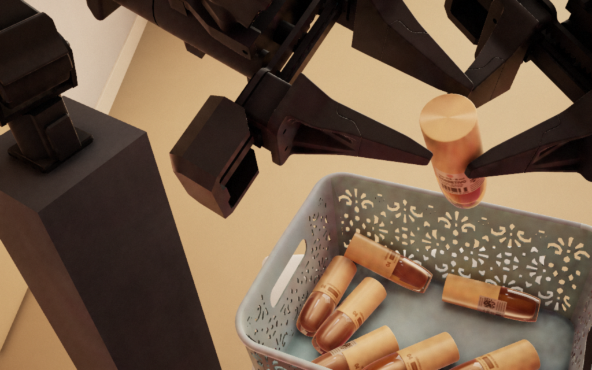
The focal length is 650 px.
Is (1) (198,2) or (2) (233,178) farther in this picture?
(2) (233,178)

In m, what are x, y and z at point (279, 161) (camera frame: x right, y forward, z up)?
(-0.008, 0.328, 0.012)

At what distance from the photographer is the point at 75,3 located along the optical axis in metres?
1.670

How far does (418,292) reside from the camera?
0.644m

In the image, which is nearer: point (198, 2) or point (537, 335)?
point (198, 2)

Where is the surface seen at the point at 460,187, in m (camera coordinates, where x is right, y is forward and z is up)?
(0.088, 0.347, -0.001)

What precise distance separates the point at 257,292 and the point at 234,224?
0.935 meters

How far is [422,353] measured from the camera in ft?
1.844

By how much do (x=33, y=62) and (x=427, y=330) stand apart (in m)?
0.432

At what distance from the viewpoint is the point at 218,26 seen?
0.972 ft

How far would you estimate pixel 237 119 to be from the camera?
28.4 cm

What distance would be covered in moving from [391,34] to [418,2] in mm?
1944

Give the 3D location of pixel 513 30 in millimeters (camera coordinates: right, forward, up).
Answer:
(113, 336, 80)

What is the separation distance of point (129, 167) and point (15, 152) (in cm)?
11.5

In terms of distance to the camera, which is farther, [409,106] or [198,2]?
[409,106]

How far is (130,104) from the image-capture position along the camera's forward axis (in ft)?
6.116

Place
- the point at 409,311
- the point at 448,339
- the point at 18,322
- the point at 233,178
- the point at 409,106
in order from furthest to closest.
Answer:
the point at 409,106, the point at 18,322, the point at 409,311, the point at 448,339, the point at 233,178

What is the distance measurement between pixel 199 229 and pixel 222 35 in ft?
3.892

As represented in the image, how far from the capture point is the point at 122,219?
693mm

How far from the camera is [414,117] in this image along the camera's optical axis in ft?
5.541

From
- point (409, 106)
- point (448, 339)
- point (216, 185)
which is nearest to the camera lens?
point (216, 185)

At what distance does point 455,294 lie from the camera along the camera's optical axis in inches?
24.12

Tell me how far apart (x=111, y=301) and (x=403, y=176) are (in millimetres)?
935
